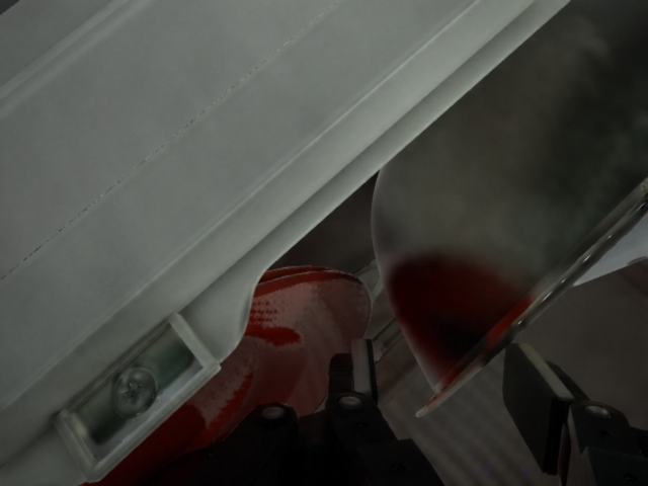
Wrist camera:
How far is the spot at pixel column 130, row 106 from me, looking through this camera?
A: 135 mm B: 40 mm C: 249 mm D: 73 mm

D

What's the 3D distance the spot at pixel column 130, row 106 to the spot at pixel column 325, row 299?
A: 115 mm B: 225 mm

A

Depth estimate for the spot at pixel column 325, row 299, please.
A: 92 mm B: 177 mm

B

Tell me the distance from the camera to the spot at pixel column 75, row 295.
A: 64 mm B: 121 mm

A

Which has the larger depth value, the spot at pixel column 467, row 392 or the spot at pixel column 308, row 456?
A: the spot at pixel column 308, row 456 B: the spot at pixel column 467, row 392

B

